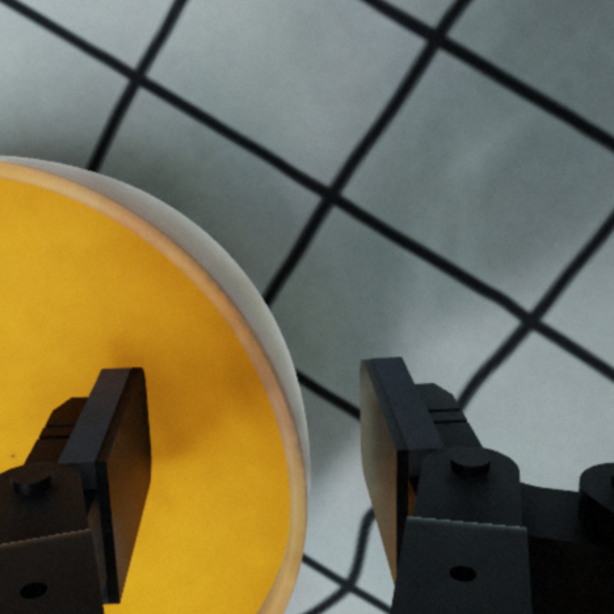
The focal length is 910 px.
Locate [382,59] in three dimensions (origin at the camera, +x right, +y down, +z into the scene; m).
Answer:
(0.015, -0.050, 0.182)

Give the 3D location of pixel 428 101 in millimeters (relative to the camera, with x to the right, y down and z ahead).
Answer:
(24, -41, 183)

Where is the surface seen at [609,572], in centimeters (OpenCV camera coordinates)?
(3.5, 3.1, 10.8)

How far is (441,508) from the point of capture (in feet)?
0.349

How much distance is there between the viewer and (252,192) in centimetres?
19.5

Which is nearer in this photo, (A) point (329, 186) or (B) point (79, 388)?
(B) point (79, 388)

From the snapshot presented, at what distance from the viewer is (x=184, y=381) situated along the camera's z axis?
0.156m

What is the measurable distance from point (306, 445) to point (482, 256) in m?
0.060

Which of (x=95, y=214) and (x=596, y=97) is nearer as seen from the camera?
(x=95, y=214)

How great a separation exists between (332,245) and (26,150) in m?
0.073

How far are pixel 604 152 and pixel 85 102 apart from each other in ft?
0.357

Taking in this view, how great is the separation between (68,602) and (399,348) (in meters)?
0.126

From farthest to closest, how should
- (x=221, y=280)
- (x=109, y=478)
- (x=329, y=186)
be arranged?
(x=329, y=186)
(x=221, y=280)
(x=109, y=478)

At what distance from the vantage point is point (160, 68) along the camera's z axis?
0.623ft

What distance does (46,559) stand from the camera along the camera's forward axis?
8.9 centimetres

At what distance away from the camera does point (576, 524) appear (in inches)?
4.41

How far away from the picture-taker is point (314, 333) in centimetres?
20.2

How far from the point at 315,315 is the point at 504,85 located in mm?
63

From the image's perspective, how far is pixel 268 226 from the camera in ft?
0.645

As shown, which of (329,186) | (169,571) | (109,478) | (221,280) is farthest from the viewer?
(329,186)

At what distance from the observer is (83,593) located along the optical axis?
0.084 m

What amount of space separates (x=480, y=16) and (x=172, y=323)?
0.085 meters

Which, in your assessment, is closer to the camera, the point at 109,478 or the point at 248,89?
the point at 109,478
